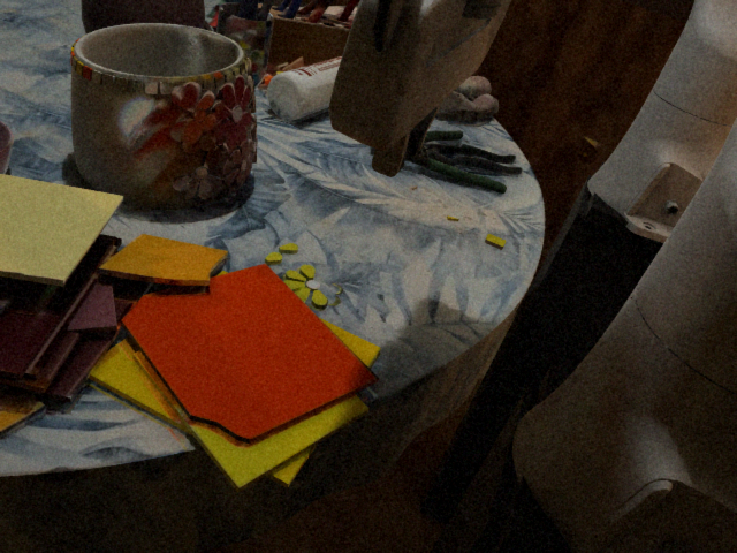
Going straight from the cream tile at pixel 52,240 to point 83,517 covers 182 millimetres.
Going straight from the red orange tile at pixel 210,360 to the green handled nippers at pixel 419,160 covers 418 millimetres.
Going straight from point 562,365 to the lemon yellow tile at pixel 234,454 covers 646 millimetres.
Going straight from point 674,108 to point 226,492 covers 629 millimetres.
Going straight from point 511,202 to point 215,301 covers 427 millimetres.
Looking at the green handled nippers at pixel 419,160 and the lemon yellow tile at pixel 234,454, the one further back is the green handled nippers.
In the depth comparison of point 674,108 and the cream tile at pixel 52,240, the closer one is the cream tile at pixel 52,240.
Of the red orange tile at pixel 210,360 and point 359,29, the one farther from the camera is the red orange tile at pixel 210,360.
